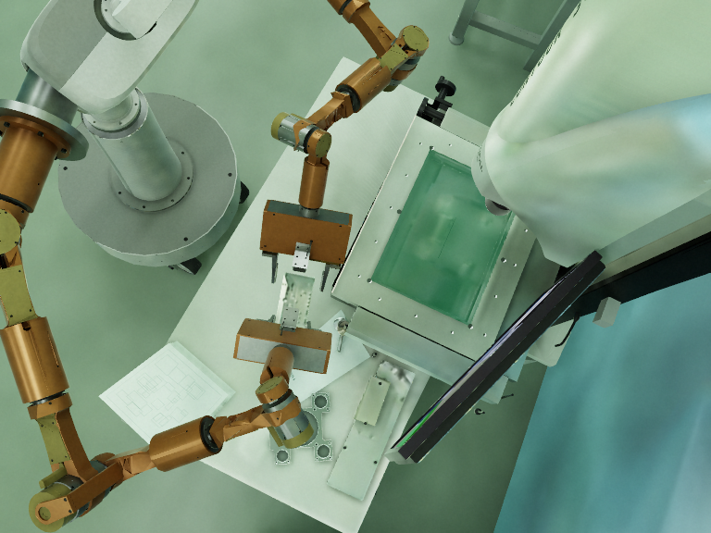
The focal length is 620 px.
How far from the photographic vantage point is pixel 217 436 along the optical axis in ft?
2.968

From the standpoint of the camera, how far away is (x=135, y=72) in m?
1.020

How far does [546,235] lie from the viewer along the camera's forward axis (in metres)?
1.031

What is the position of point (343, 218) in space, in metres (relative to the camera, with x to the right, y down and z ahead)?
(-0.021, -0.085, 1.106)

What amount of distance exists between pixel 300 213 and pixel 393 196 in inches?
12.35

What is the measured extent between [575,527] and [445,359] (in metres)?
0.685

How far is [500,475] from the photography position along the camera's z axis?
84.56 inches

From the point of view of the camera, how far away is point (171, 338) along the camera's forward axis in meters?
1.469

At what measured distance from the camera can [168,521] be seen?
201.8cm

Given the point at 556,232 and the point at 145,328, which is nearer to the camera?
the point at 556,232

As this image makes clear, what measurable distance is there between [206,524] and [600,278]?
1.523 metres

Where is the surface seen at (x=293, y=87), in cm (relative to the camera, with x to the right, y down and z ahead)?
(-23.9, -69.5, 241.8)

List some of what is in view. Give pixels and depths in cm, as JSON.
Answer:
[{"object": "short block", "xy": [371, 394], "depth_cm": 144.9}, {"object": "grey long metal plate", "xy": [355, 469], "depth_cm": 142.9}, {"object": "black monitor", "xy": [500, 360], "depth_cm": 91.7}]

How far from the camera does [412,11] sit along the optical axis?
2.545 m

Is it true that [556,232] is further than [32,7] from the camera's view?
No

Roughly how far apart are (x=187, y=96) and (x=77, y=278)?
787mm

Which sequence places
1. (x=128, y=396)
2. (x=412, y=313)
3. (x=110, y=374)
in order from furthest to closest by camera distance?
(x=110, y=374), (x=128, y=396), (x=412, y=313)

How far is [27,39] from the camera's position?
94.7cm
